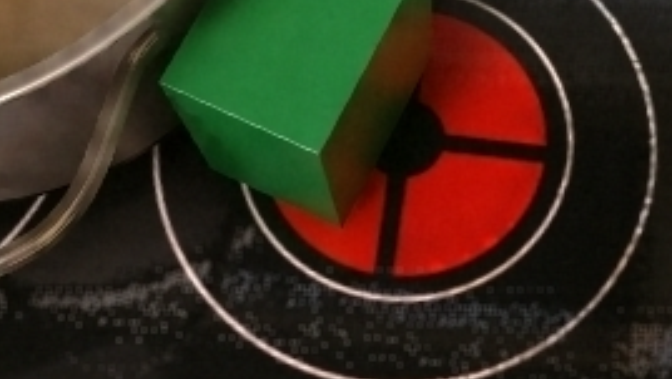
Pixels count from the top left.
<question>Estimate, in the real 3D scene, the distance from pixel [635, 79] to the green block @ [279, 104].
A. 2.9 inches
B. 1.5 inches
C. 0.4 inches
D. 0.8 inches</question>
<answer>A</answer>
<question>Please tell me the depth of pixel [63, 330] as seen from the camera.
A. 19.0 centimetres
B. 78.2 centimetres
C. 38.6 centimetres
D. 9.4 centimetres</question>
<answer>A</answer>
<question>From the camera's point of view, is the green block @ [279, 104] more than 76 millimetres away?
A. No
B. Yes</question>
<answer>B</answer>
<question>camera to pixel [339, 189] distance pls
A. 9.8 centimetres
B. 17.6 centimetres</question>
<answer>B</answer>
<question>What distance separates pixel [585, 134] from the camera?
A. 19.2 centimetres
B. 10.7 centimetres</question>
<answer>A</answer>
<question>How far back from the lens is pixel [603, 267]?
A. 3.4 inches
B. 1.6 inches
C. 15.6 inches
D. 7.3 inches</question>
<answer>D</answer>
